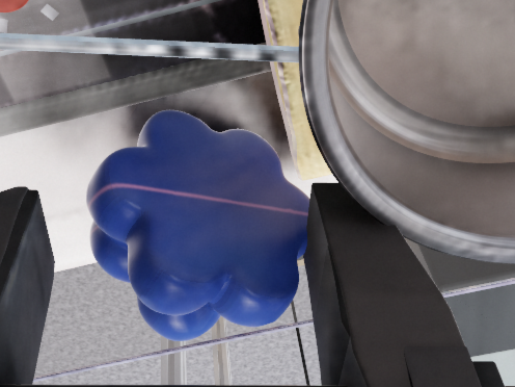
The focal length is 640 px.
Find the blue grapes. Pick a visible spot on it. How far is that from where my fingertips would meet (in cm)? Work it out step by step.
Where the fingertips would meet: pixel (185, 232), depth ≈ 12.6 cm
Blue grapes: pixel (201, 236), depth ≈ 11.4 cm
Forward = object depth - fingertip depth = 11.4 - 12.6 = -1.2 cm
Right of the fingertips ≈ 0.3 cm
Down from the fingertips ≈ -0.1 cm
Straight-line distance = √(forward² + right² + down²) = √((-1.2)² + 0.3² + (-0.1)²) = 1.2 cm
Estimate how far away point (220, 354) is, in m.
0.894
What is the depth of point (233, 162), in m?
0.131
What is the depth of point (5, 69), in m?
0.127
